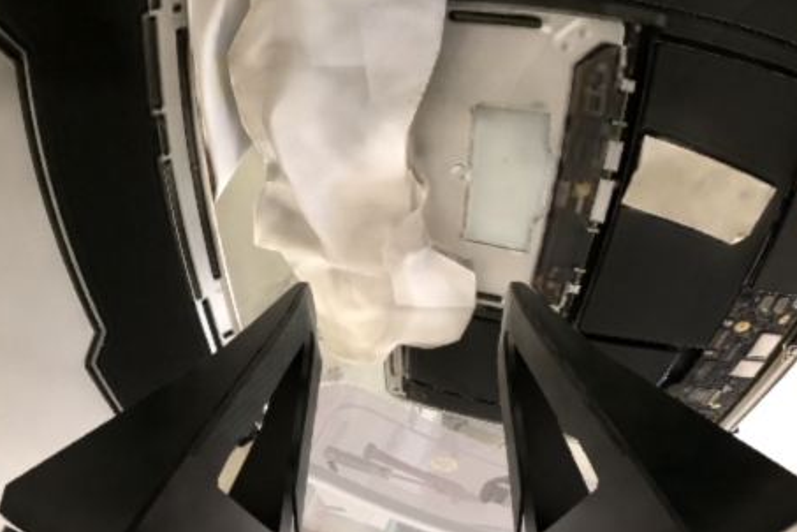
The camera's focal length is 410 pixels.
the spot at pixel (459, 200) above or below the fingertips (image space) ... above
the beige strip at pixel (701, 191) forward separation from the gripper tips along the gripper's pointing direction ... 0.021m
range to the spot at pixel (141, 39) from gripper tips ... 0.108m
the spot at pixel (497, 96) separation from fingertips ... 0.068m
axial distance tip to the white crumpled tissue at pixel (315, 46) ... 0.054m
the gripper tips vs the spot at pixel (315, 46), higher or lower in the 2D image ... lower
